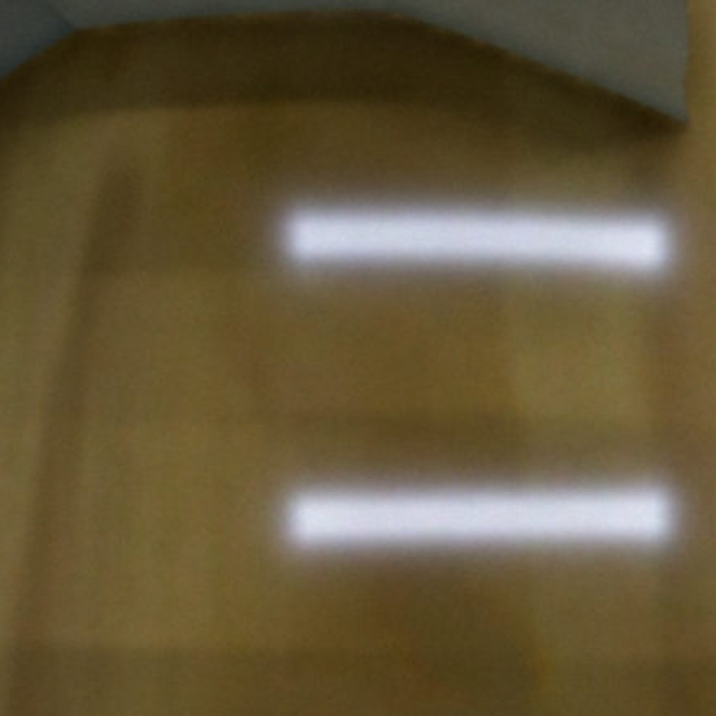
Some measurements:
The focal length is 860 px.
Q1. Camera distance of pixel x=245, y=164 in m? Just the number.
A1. 0.101

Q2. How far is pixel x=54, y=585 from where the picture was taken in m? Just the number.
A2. 0.100

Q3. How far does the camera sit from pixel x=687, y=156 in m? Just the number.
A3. 0.095

